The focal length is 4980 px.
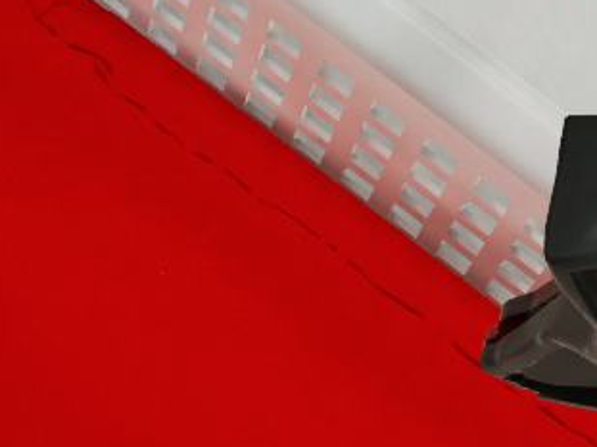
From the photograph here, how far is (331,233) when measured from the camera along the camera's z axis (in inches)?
35.01

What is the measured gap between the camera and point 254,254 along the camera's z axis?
0.890 metres

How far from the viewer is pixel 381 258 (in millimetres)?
889

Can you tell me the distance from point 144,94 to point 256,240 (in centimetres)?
3.3

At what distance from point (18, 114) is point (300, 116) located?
53mm

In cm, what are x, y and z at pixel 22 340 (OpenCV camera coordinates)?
(-4.9, 2.1, 88.9)

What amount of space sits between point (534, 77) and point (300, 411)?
93mm

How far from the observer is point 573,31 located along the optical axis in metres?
0.942

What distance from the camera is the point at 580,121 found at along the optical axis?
1.951 ft

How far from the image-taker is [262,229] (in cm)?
89.0

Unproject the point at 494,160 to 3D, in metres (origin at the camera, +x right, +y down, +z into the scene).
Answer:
(0.033, -0.011, 0.833)

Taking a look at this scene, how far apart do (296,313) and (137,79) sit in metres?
0.051

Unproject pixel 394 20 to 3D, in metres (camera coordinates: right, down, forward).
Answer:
(0.016, -0.034, 0.830)

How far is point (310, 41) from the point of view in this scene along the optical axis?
2.767ft

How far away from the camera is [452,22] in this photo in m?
0.943

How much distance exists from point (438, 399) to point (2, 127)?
92mm

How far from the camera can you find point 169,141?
0.892m

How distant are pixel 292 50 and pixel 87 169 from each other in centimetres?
5.5
